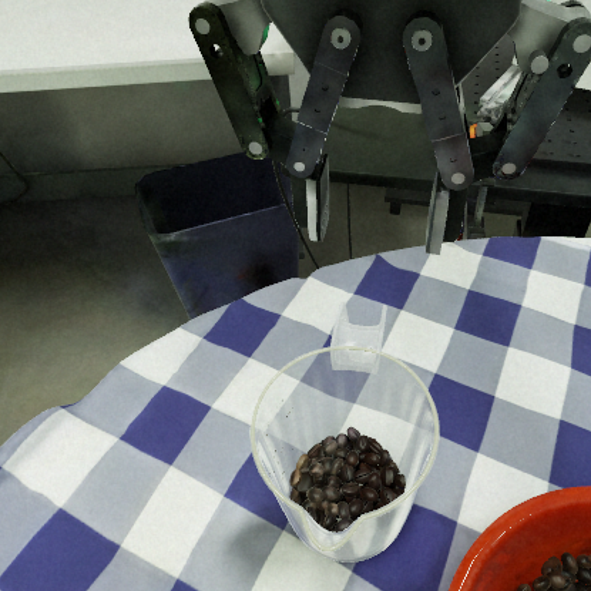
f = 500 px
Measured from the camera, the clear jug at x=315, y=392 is 26.7 centimetres away.
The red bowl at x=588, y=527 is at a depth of 22.5 centimetres.
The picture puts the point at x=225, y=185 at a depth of 122.2 centimetres.
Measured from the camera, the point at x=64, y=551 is 28.2 centimetres away.
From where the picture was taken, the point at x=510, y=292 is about 37.7 centimetres away.
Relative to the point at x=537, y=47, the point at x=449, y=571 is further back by 10.0 centimetres.
